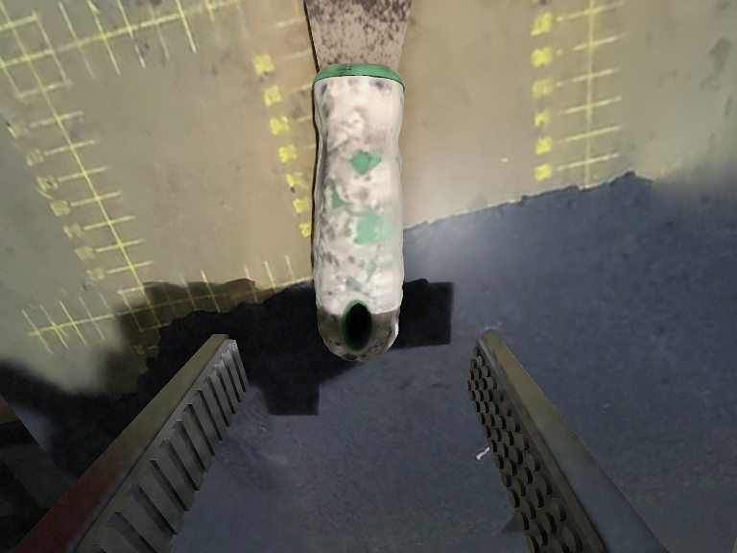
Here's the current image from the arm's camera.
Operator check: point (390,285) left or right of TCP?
right
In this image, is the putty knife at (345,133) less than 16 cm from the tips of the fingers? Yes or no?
yes
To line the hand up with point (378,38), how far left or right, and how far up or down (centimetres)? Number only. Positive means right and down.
(+0.8, -10.0)
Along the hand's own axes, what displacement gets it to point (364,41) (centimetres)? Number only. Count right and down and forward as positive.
(+0.3, -9.9, +4.9)
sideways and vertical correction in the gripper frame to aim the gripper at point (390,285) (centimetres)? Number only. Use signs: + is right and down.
(+1.3, -1.6)
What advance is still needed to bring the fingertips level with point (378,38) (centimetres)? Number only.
4.9
